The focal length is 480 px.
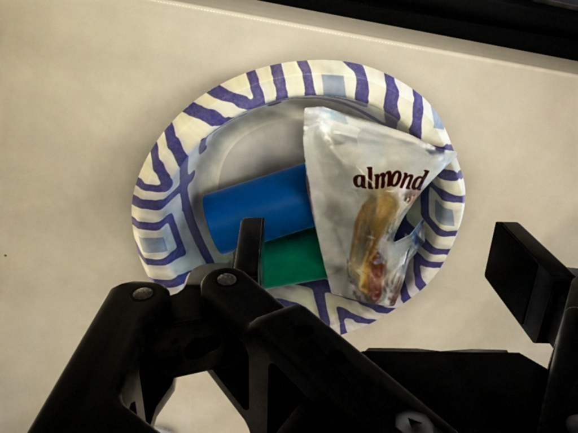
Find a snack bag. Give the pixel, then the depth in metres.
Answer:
(359, 163), 0.194 metres

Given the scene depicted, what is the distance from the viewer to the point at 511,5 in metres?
0.270

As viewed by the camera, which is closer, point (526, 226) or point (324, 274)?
point (324, 274)

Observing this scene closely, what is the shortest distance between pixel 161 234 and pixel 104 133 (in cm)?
5.4

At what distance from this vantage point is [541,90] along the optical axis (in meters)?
0.242

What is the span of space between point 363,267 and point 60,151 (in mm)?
146

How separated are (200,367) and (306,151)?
0.359ft

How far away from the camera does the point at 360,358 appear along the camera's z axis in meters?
0.083

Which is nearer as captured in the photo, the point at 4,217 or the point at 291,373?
the point at 291,373

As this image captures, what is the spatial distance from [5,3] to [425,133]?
171mm

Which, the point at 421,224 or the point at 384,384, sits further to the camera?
the point at 421,224

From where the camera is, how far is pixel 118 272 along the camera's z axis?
262 mm

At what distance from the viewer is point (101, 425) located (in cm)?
7.4

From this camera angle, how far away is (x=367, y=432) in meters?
0.070

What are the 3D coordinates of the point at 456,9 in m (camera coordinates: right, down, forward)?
(0.093, -0.114, 0.266)

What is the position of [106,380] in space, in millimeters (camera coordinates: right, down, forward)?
(-31, 28, 83)

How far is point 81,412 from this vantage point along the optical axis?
7.6 cm

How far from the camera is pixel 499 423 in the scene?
7.9 cm
